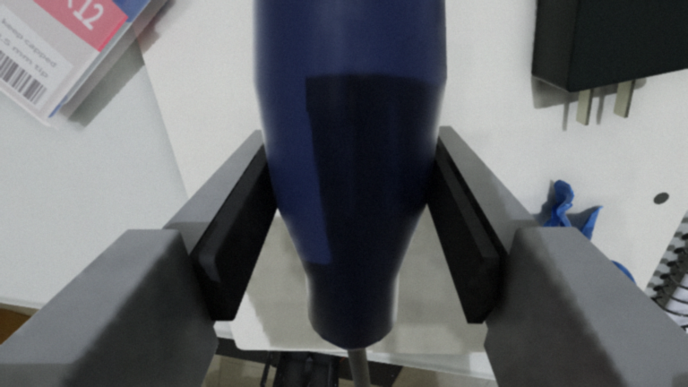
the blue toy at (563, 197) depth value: 5.6 inches
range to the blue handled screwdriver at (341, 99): 1.8 inches
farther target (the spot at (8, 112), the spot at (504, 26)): The spot at (8, 112)
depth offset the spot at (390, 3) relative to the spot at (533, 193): -4.2 inches
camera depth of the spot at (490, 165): 5.6 inches
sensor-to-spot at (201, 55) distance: 4.9 inches
